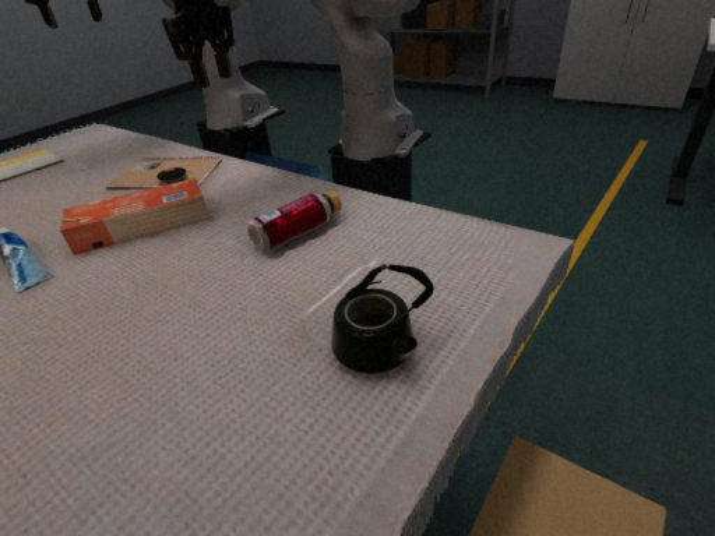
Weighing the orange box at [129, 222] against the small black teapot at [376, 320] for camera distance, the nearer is the small black teapot.
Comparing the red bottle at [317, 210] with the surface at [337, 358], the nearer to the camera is the surface at [337, 358].
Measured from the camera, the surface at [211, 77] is 116.2 cm away.
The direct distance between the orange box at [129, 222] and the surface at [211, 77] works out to 59.9 cm.
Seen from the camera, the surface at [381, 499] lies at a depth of 37.8 cm.
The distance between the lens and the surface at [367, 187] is 101.3 cm.
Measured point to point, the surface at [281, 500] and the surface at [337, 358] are 15.9 cm apart.
